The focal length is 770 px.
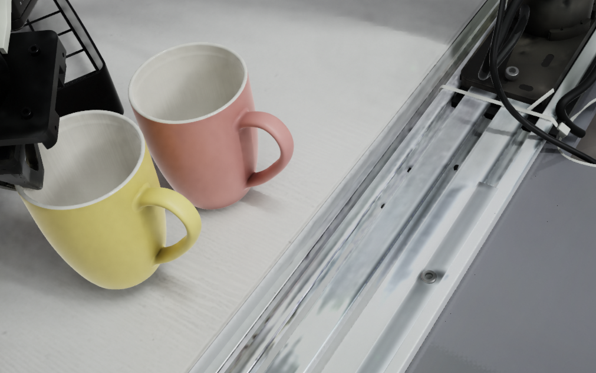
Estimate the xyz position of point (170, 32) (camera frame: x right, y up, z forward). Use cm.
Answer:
(-12.0, 14.4, 72.9)

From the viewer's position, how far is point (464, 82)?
0.617 m

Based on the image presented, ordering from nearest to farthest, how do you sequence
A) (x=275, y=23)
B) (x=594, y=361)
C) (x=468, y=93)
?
(x=594, y=361) → (x=468, y=93) → (x=275, y=23)

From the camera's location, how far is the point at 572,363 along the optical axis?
1.530 ft

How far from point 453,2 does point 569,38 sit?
0.123 meters

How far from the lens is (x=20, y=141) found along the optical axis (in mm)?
381

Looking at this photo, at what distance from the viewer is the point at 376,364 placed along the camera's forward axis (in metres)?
0.463

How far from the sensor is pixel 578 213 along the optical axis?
0.539 meters

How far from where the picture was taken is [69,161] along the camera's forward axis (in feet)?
1.671

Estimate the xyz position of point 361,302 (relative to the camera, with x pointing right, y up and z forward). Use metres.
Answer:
(0.041, -0.076, 0.505)

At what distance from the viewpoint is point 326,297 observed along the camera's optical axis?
0.499 metres

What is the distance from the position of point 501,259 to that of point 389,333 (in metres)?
0.101

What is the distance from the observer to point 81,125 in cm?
49.4

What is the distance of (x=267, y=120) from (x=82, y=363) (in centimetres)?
20.0

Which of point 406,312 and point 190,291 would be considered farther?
point 190,291

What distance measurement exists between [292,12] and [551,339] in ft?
1.288

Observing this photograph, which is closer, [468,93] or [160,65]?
[160,65]
